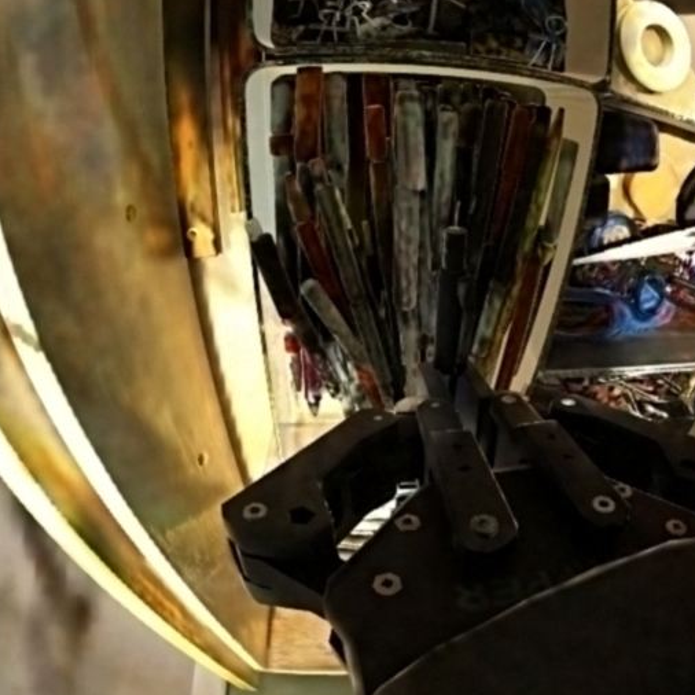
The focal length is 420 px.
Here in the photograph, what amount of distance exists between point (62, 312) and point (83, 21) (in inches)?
4.12

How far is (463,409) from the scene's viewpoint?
151 mm

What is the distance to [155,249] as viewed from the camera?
7.43 inches

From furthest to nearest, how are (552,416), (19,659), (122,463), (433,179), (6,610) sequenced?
(6,610) → (19,659) → (433,179) → (122,463) → (552,416)

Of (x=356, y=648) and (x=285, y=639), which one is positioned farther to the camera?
(x=285, y=639)

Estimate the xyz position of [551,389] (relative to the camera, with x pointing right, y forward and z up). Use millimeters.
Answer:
(150, 283, -32)

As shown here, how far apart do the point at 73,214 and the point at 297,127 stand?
97 mm

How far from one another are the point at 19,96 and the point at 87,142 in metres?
0.040

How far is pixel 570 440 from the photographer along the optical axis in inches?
3.53

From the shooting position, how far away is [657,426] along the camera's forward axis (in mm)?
95

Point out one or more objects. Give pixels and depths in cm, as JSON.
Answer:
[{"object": "loose pen", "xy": [403, 261], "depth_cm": 18.7}, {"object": "black pen", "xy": [455, 311], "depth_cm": 13.7}]

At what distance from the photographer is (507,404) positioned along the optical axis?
4.69 inches

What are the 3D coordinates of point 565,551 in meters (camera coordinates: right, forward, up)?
(0.041, 0.065, -0.039)

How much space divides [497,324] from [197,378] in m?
0.182

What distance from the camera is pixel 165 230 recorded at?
198 mm

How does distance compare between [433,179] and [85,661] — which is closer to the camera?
[433,179]

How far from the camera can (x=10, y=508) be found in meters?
0.560

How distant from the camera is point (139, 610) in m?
0.182
